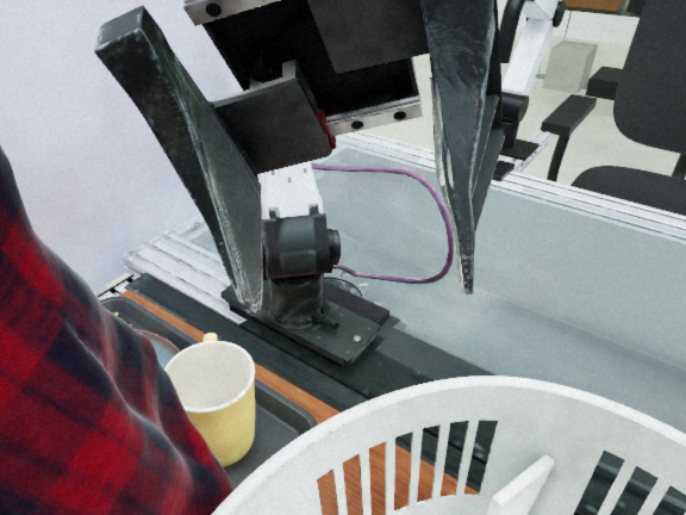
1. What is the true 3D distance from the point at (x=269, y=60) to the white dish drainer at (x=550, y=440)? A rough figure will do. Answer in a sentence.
Between the point at (x=269, y=60) and the white dish drainer at (x=550, y=440), the distance is 34 cm.
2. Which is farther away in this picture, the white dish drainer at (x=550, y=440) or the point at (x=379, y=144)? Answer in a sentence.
When the white dish drainer at (x=550, y=440) and the point at (x=379, y=144) are compared by camera distance, the farther is the point at (x=379, y=144).
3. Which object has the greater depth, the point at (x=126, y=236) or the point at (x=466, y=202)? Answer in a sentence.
Depth comparison of the point at (x=126, y=236) and the point at (x=466, y=202): the farther is the point at (x=126, y=236).
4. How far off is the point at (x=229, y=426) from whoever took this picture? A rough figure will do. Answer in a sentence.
From the viewpoint of this photo, the point at (x=229, y=426) is 46 cm away.
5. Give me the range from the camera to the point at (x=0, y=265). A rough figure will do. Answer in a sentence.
The point at (x=0, y=265) has a depth from the camera of 16 cm.
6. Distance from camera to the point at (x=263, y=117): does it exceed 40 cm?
No.
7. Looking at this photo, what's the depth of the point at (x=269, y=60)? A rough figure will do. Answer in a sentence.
The photo places the point at (x=269, y=60) at a depth of 22 cm.
